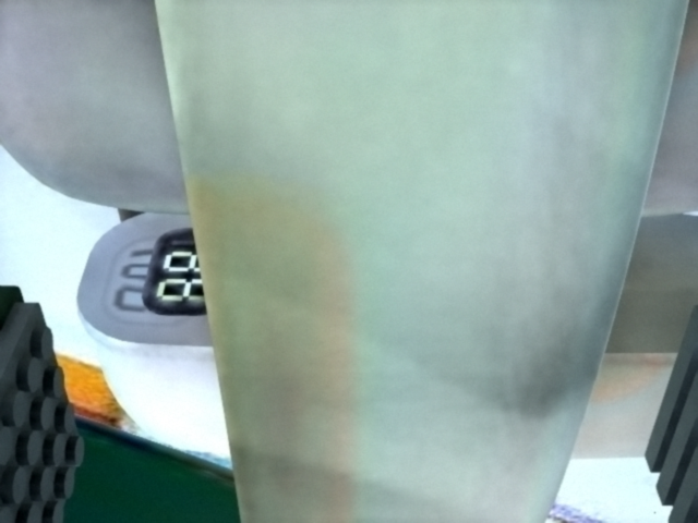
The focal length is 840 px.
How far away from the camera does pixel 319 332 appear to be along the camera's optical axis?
0.228 feet

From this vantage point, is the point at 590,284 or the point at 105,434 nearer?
the point at 590,284

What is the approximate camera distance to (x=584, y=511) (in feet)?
0.901

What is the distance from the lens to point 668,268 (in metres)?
0.134

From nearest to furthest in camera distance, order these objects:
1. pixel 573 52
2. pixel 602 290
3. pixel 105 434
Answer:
pixel 573 52, pixel 602 290, pixel 105 434

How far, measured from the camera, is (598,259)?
0.236 feet

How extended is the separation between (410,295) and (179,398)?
0.071 metres

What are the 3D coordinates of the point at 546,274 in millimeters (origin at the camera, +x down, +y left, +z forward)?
(1, -16, 67)

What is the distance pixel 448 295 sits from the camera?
0.221 ft

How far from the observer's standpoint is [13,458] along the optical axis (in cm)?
7.3

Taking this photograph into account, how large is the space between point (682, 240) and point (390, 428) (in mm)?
82

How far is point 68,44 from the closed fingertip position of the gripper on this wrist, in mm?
46

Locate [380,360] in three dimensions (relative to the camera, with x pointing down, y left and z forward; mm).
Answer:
(9, -3, 72)

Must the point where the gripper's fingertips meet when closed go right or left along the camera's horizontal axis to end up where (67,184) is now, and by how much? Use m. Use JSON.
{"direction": "left", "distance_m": 0.037}

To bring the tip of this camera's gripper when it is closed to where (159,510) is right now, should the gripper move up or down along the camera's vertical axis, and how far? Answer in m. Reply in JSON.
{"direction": "down", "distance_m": 0.076}

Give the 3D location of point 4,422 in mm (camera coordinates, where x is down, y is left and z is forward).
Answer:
(14, 29, 71)

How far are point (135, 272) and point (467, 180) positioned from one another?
83 mm

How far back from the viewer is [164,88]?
92 millimetres

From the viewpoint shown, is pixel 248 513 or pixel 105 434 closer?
pixel 248 513

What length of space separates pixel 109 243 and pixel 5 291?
2.34 inches

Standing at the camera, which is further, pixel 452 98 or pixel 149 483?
pixel 149 483

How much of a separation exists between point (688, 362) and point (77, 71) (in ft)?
0.230

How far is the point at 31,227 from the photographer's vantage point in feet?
0.636

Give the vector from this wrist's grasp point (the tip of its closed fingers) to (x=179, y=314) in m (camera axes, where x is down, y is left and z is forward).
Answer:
(-0.002, 0.027, 0.037)

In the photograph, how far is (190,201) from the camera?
60mm

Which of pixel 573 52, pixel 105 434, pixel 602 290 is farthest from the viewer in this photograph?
pixel 105 434
